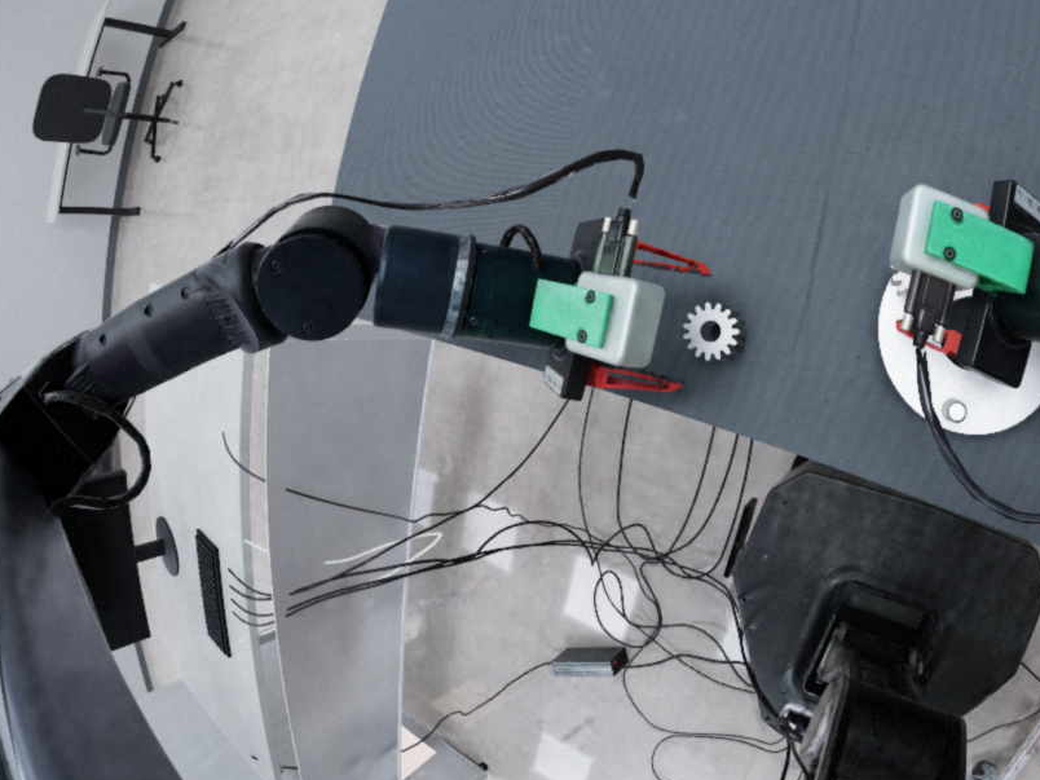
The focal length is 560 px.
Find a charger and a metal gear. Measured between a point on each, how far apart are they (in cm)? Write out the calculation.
Charger: at (568, 664), depth ~ 155.5 cm
Metal gear: at (715, 316), depth ~ 37.9 cm
Offset across the image ~ 70.0 cm
Depth offset = 155.5 - 37.9 = 117.6 cm
Straight-line distance = sqrt(offset across the image**2 + depth offset**2) = sqrt(70.0**2 + 117.6**2) = 136.9 cm
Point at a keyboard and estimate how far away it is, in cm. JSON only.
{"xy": [207, 565], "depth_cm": 122.6}
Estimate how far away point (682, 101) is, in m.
0.381
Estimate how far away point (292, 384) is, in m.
0.905
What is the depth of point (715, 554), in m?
1.385
